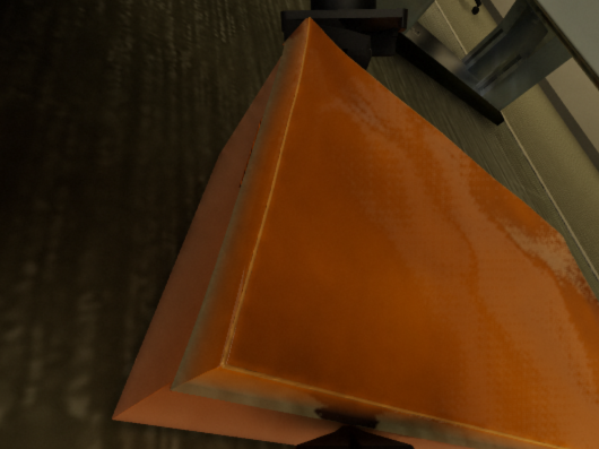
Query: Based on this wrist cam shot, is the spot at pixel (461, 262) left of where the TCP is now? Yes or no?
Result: No.
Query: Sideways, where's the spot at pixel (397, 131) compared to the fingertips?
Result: The left/right displacement of the spot at pixel (397, 131) relative to the tool tip is 41 mm right.
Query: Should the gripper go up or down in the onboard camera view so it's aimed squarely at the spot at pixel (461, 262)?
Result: In the camera picture, the jaws need to travel toward the spot at pixel (461, 262) by going up.
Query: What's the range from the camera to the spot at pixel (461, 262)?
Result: The spot at pixel (461, 262) appears at a camera distance of 215 mm.
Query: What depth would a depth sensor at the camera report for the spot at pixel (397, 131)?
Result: Along the camera's viewing axis, the spot at pixel (397, 131) is 257 mm out.
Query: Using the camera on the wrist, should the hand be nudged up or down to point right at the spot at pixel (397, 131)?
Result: In image space, the end effector points at the spot at pixel (397, 131) after moving up.
